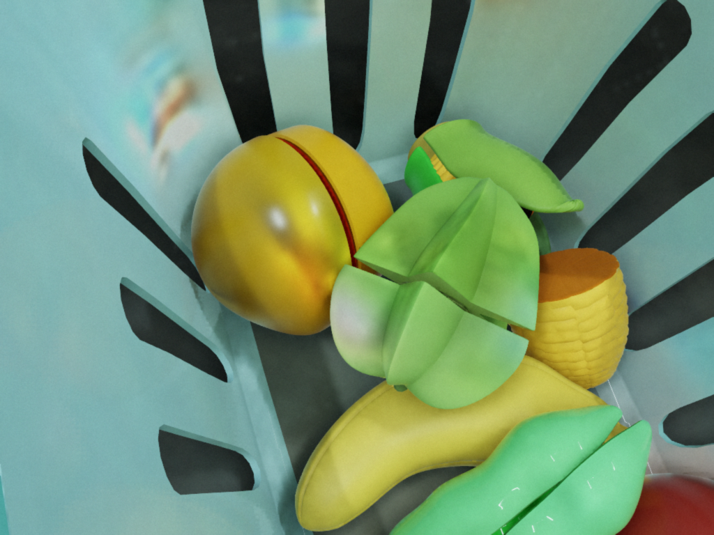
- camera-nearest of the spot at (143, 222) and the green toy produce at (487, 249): the green toy produce at (487, 249)
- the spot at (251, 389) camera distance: 20.7cm
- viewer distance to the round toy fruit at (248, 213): 17.1cm
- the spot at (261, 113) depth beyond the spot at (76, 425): 15.2cm
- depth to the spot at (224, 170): 18.1cm
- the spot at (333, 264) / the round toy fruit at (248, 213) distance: 2.5cm
